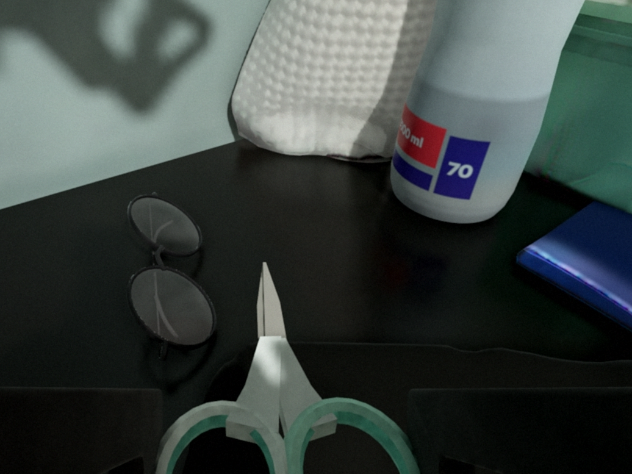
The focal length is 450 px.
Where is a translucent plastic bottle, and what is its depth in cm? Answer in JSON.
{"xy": [484, 66], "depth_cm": 24.7}
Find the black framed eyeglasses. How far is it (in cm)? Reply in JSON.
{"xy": [189, 318], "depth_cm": 22.6}
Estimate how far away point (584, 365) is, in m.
0.209
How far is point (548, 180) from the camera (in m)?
0.348
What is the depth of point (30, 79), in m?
0.299
